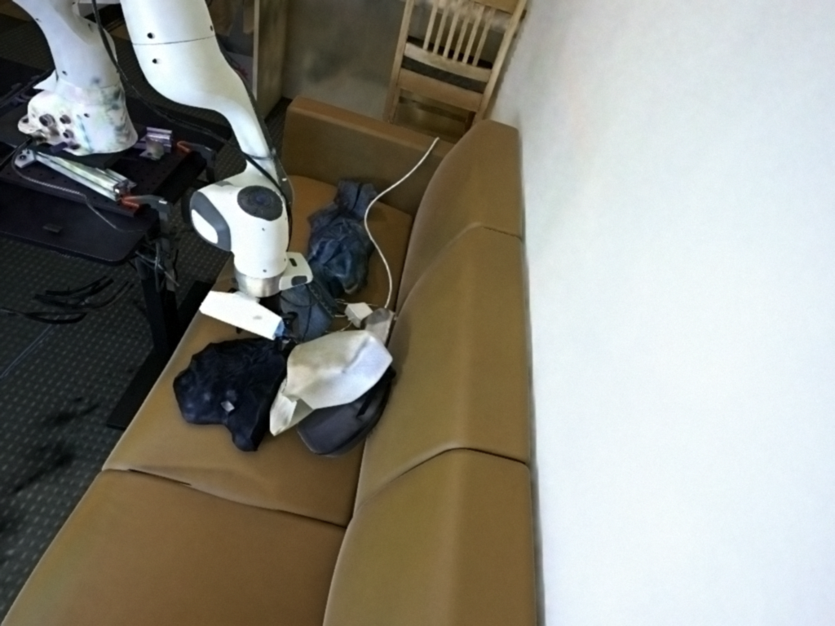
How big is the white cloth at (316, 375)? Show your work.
Real size: about 25.2 cm
Edges: (276, 394), (384, 346)
Size in the image = sqrt((384 - 276)^2 + (394 - 346)^2) = 118 px
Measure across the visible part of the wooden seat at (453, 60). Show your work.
Real size: about 47.3 cm
Edges: (397, 48), (499, 71)
Size in the image = sqrt((499 - 397)^2 + (71 - 48)^2) = 105 px
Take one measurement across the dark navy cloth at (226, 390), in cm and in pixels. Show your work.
Real size: about 22.7 cm
Edges: (211, 424), (251, 338)
Size in the image = sqrt((251 - 211)^2 + (424 - 338)^2) = 95 px
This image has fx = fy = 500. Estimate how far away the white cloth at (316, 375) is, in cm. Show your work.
Distance from the camera = focal length * real size / size in the image = 500 * 25.2 / 118 = 106.8 cm
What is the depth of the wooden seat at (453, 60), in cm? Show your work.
Distance from the camera = focal length * real size / size in the image = 500 * 47.3 / 105 = 225.2 cm
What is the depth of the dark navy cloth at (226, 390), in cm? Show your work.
Distance from the camera = focal length * real size / size in the image = 500 * 22.7 / 95 = 119.5 cm
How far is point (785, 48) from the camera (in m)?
0.486
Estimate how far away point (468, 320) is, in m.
0.981
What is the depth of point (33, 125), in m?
1.081
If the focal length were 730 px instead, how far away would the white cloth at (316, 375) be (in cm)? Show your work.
Distance from the camera = focal length * real size / size in the image = 730 * 25.2 / 118 = 155.9 cm
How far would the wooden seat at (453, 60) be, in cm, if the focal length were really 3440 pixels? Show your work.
Distance from the camera = focal length * real size / size in the image = 3440 * 47.3 / 105 = 1549.6 cm
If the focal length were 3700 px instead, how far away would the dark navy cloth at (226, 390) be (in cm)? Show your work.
Distance from the camera = focal length * real size / size in the image = 3700 * 22.7 / 95 = 884.1 cm
